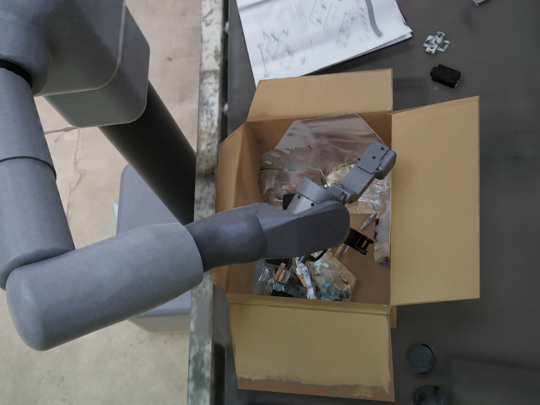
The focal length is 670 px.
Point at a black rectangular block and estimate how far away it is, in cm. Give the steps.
Position in the image: (446, 77)
Edge pixels: (431, 70), (458, 80)
Apparent span = √((458 - 431)² + (80 - 70)²) = 29 px
Actual span ≈ 5.1 cm
Depth = focal length · actual span / apparent span = 670 · 5.1 / 29 = 117.8 cm
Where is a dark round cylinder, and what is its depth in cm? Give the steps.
Position in the image: (421, 356)
Edge pixels: (420, 341), (420, 374)
Apparent span = 374 - 341 = 33 px
Actual span ≈ 5.0 cm
Depth = focal length · actual span / apparent span = 670 · 5.0 / 33 = 101.5 cm
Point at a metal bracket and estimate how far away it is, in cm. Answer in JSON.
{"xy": [438, 41], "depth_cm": 120.9}
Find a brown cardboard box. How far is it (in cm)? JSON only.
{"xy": [444, 141], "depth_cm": 96.6}
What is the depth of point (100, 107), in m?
1.091
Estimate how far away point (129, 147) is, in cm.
127.2
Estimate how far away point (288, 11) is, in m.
1.307
